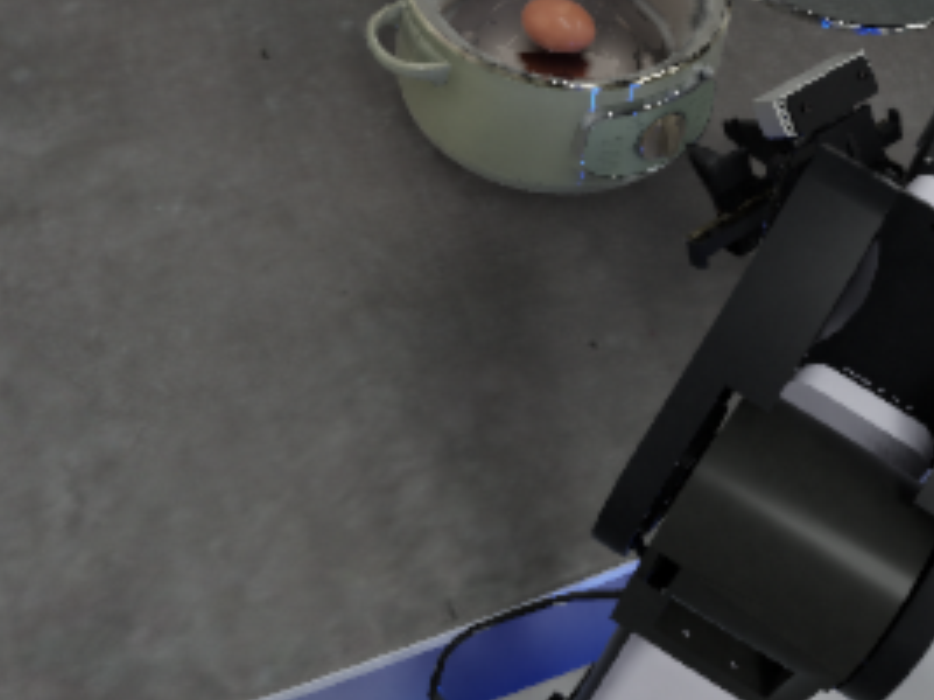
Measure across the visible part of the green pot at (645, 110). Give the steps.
True size ≈ 23.4 cm
Edges: (389, 3), (720, 58)
Apparent size = √((720 − 389)² + (58 − 3)²) = 336 px
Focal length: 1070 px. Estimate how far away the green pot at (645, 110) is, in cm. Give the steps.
Distance = focal length × true size ÷ apparent size = 1070 × 23.4 ÷ 336 = 74.5 cm
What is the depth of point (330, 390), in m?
0.702
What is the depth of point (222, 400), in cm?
69.0
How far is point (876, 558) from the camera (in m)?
0.237
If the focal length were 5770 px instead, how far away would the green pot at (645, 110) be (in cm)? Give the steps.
Distance = focal length × true size ÷ apparent size = 5770 × 23.4 ÷ 336 = 401.8 cm
